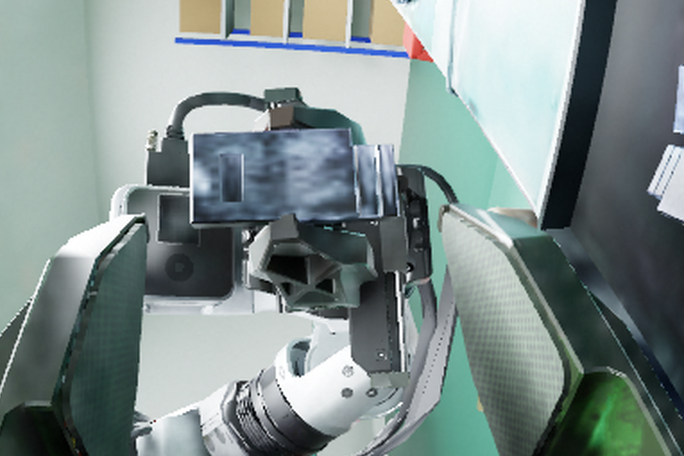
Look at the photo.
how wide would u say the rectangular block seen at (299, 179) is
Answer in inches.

around 0.7 inches

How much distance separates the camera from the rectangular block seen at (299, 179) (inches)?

around 4.7 inches

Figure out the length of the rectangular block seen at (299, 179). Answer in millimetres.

around 41 millimetres

